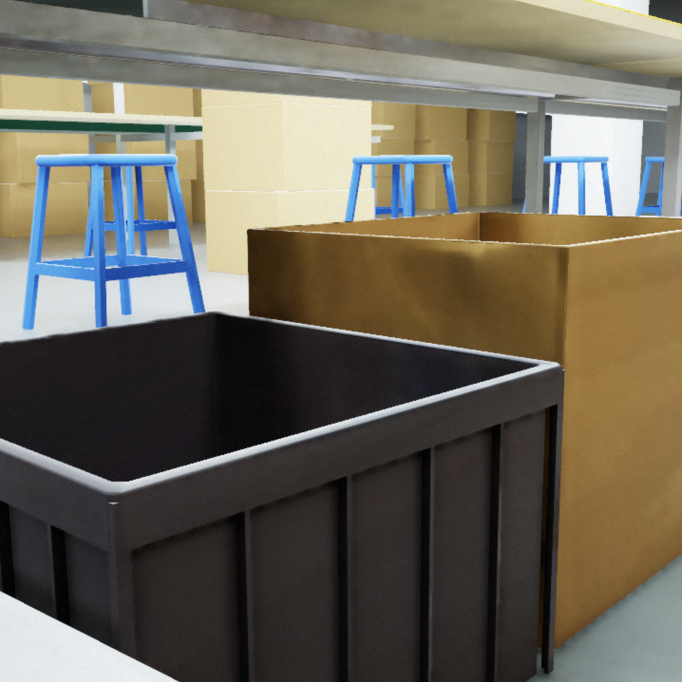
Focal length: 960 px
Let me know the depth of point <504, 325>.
0.838 m.
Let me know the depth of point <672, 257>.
0.952 m.
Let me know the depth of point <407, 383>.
0.876 m.
